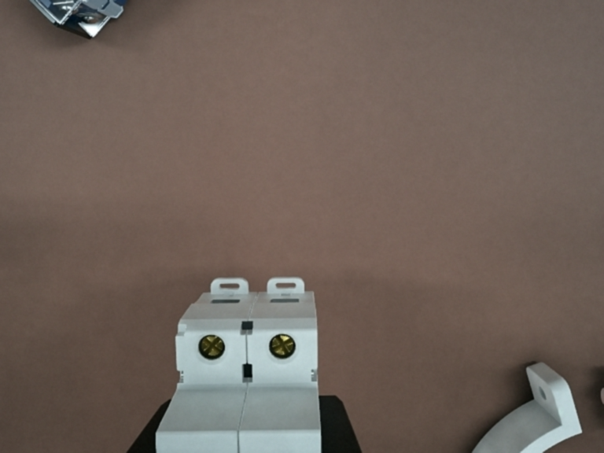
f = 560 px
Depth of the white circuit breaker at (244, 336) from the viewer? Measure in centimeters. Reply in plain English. The estimated depth of the white circuit breaker at (244, 336) from the camera is 14.3 centimeters.
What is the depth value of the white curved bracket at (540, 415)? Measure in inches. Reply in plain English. The white curved bracket at (540, 415) appears at a camera distance of 9.1 inches.
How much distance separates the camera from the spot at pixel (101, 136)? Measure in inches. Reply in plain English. The spot at pixel (101, 136) lies at roughly 8.9 inches from the camera.
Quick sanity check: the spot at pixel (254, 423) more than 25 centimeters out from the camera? No.
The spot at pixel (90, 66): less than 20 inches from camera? Yes.
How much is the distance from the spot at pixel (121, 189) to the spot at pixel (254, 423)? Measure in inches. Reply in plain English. The direct distance between the spot at pixel (121, 189) and the spot at pixel (254, 423) works out to 5.3 inches.
